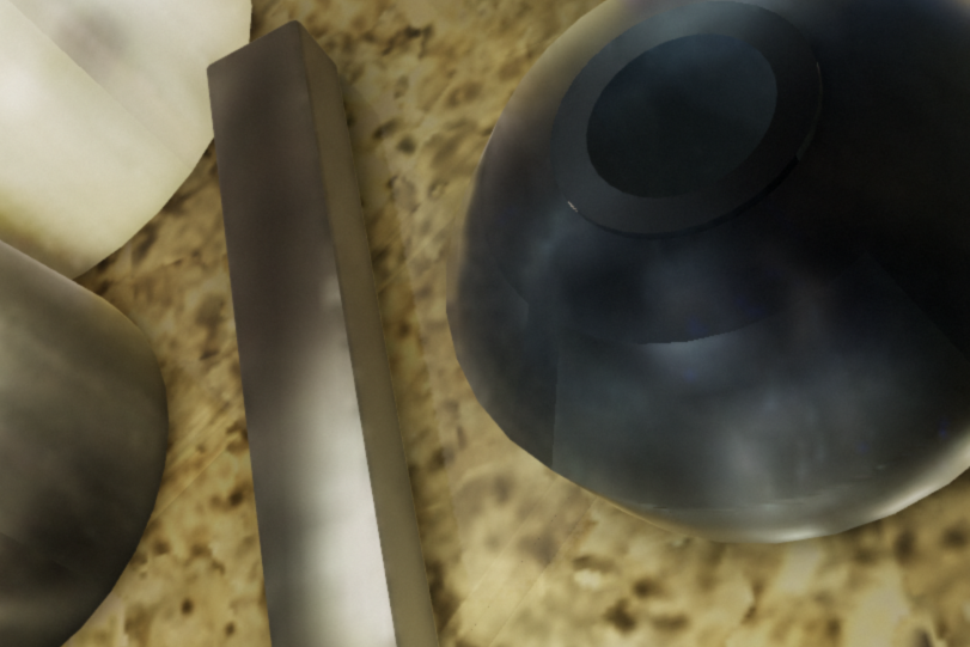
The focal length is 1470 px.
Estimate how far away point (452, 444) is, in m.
0.34
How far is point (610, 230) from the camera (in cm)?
25.7
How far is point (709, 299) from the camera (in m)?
0.25
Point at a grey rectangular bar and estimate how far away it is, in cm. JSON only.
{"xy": [384, 627], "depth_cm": 29.9}
